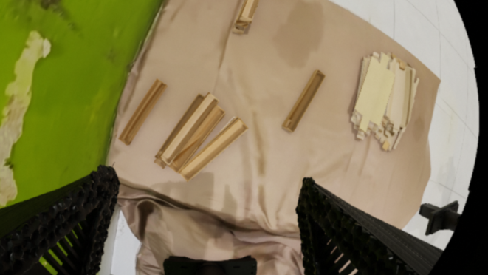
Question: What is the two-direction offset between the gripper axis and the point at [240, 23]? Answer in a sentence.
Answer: Aligning the claw with the point at [240, 23] in gripper coordinates takes 4.3cm to the right and 6.7cm up.

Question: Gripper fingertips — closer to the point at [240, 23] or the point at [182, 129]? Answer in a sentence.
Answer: The closer one is the point at [182, 129].

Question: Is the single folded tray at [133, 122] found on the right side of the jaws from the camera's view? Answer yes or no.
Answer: no

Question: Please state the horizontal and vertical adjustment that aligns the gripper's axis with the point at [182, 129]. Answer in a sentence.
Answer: The sideways and vertical offset from the gripper's axis to the point at [182, 129] is 5.6cm to the left and 10.3cm down.

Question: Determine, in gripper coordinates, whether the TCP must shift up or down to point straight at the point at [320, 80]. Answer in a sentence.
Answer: In the gripper's own frame, pointing straight at the point at [320, 80] requires the gripper to move down.

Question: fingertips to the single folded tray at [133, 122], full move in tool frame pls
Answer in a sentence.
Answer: You'd move 15.8cm to the left, 10.5cm down and 27.3cm forward.

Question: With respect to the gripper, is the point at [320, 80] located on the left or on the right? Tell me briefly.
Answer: Right for the point at [320, 80].

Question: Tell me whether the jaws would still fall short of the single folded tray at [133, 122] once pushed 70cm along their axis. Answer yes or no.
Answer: no

